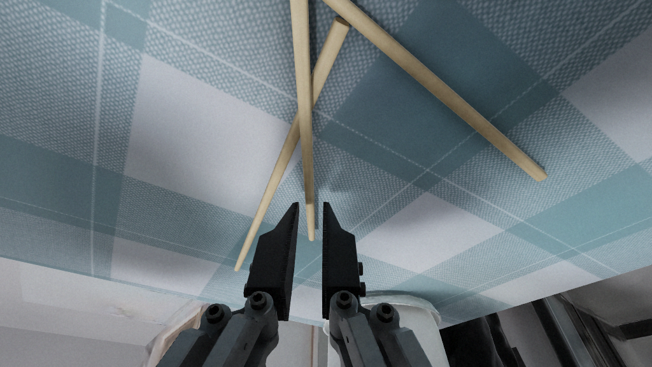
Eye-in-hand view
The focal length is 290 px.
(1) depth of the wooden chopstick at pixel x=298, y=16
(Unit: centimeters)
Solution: It's roughly 8.9 centimeters from the lens.
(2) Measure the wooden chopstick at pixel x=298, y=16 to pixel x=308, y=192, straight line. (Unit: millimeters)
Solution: Roughly 84 millimeters in a straight line.
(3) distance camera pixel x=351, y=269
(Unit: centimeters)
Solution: 10.6 centimeters from the camera.
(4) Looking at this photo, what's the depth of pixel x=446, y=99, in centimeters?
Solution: Its depth is about 11.5 centimeters.
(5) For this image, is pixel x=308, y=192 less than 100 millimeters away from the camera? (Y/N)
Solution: N
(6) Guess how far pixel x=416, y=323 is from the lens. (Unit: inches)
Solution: Estimated at 10.1 inches.
